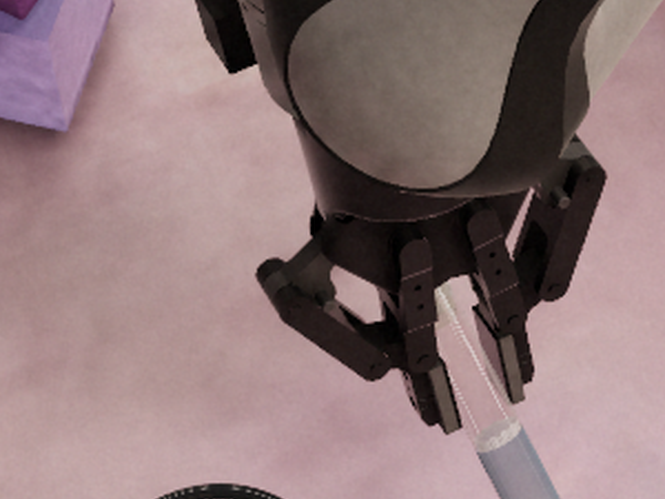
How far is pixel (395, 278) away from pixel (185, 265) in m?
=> Approx. 0.20 metres.
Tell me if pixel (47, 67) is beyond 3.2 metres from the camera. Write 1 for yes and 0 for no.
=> 0
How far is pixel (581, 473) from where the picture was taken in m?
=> Approx. 1.25 metres.
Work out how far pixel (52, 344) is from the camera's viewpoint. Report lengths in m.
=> Approx. 1.29 metres.
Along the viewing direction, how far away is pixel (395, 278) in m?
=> Approx. 1.12 metres.
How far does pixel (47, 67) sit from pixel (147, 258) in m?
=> Approx. 0.09 metres.
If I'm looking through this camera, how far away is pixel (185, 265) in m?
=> Approx. 1.31 metres.
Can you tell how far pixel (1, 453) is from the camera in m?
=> Approx. 1.27 metres.
